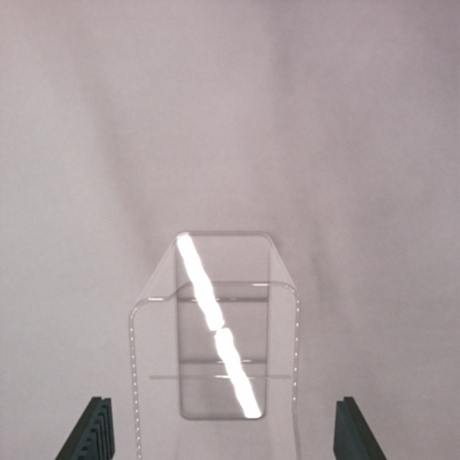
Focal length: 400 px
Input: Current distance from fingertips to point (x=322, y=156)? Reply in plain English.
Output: 5.7 inches from the fingertips.
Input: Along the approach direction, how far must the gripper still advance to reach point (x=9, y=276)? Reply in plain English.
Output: Still 3.6 inches.
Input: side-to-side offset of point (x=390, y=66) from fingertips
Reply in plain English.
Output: Just about 3.4 inches right.
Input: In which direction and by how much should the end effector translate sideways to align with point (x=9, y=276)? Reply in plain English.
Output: It comes to 5.0 inches left.
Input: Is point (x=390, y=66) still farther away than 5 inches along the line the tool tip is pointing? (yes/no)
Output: no
